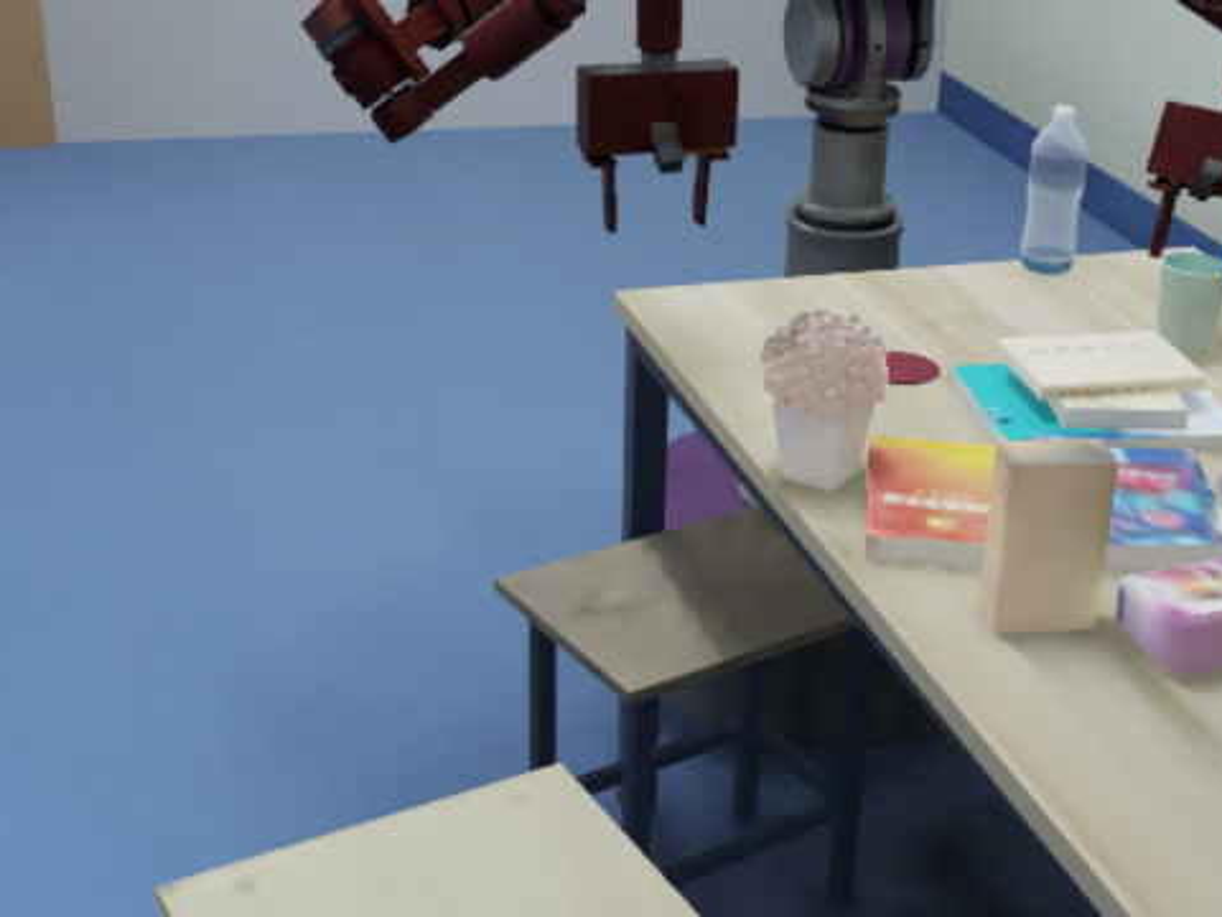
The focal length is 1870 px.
Input: The pink flowers width? Answer in feet. Leave out the unit.
Output: 0.3
Input: Guess the length of the pink flowers. Answer in feet. Leave out the unit.
Output: 0.6
Input: How long is it, the tan box at (x=1022, y=566)? Answer in feet. Leave out the unit.
Output: 0.5
